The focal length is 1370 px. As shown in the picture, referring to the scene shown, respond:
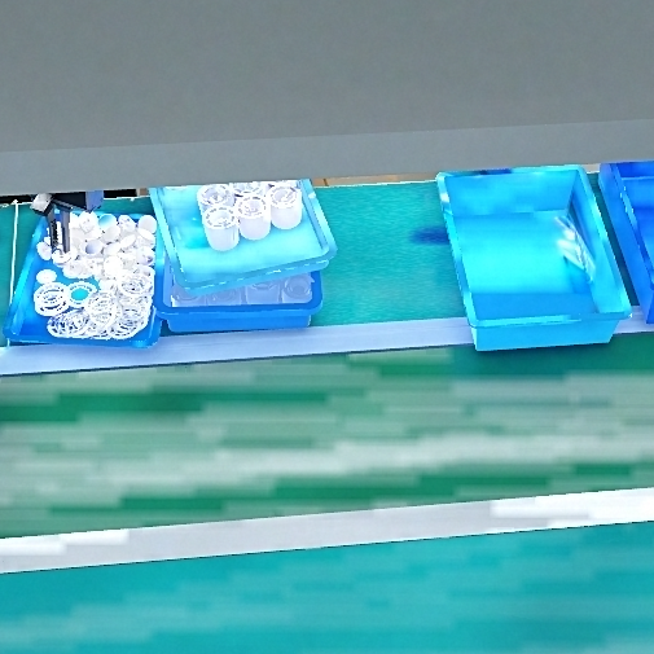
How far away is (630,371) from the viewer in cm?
225.2

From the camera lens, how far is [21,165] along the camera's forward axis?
98.0 cm

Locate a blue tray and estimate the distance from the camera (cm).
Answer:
[163,280], 228.0 cm

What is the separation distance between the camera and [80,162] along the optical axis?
0.983 metres

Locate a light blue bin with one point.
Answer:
(530, 225)

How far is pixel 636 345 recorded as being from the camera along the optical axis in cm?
229.1

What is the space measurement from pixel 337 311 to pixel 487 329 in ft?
0.886

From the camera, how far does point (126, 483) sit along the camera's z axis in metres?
2.088

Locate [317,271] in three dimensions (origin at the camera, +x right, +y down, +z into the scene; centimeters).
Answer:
(-1.5, -9.2, 230.1)

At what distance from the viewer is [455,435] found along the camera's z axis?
7.073 feet

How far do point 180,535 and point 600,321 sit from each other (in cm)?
76.4

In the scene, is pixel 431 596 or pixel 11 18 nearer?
pixel 11 18

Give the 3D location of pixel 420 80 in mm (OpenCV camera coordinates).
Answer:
(69, -181, 1031)

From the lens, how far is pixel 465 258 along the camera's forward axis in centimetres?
241.9

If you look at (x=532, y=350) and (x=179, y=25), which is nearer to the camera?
(x=179, y=25)

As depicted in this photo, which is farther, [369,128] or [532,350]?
[532,350]

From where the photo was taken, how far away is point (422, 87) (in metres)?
1.025

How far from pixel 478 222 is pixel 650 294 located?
0.364 m

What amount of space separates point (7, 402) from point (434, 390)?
68.3 cm
